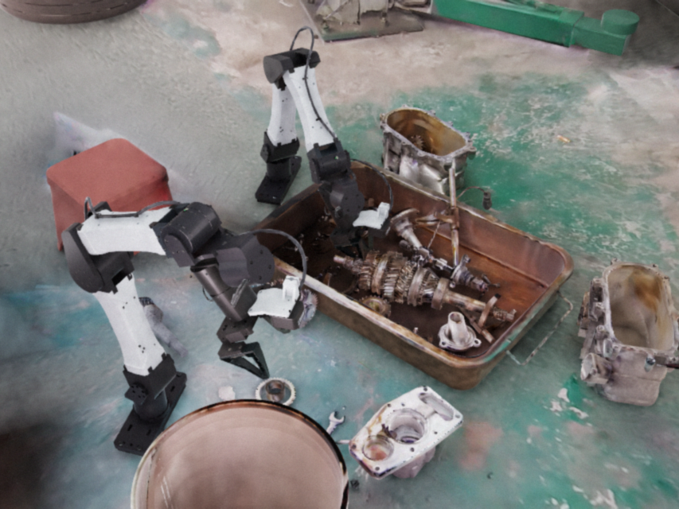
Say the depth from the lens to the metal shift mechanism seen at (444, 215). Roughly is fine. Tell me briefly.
1.9 m from the camera.
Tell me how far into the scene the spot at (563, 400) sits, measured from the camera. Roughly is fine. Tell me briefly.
About 1.7 m from the camera.
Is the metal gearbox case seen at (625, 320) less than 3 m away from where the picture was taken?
yes
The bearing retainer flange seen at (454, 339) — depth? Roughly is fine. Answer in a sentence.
I'd say 1.8 m.
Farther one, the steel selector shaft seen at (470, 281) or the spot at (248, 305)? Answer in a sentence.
I think the steel selector shaft seen at (470, 281).
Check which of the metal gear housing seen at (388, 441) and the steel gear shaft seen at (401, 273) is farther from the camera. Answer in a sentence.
The more distant is the steel gear shaft.
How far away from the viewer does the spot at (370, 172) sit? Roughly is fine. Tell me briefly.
Around 2.1 m.
